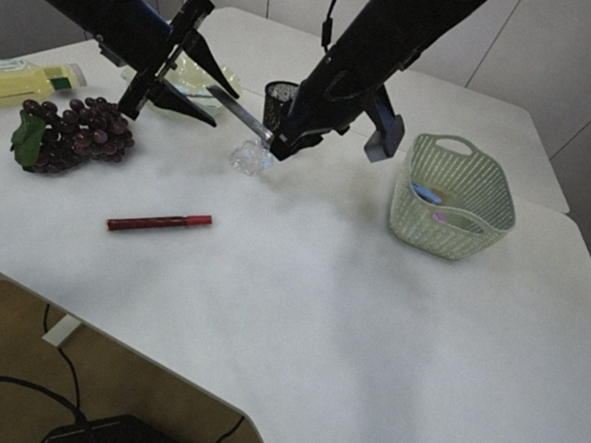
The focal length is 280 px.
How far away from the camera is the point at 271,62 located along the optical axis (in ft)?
2.716

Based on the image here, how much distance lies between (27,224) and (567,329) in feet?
2.387

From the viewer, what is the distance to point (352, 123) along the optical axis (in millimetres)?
668

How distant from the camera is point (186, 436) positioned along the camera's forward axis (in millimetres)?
803

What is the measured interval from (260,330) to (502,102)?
1154 mm

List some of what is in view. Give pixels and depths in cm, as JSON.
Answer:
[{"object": "dark red tube", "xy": [151, 222], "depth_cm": 36.3}, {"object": "clear plastic sheet", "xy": [251, 149], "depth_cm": 49.3}, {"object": "green basket", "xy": [467, 248], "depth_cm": 38.3}, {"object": "grey tube", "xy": [254, 127], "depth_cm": 34.9}]

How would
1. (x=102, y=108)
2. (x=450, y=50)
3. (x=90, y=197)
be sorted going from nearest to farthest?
(x=90, y=197)
(x=102, y=108)
(x=450, y=50)

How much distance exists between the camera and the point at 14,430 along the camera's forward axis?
0.750 meters

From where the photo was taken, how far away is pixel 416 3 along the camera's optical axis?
199 millimetres

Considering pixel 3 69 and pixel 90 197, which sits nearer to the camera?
pixel 90 197

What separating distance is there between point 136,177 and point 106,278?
175 millimetres

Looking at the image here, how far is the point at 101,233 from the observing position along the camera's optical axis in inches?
13.94

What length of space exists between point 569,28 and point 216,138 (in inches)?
42.23

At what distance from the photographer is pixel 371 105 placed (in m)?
0.255

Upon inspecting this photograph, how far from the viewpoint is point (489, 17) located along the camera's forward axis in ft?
2.846

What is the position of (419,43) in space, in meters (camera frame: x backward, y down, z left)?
(-0.220, -0.140, -0.098)

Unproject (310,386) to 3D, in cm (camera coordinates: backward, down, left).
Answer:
(-28.1, 16.9, -1.5)

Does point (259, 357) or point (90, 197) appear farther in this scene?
point (90, 197)
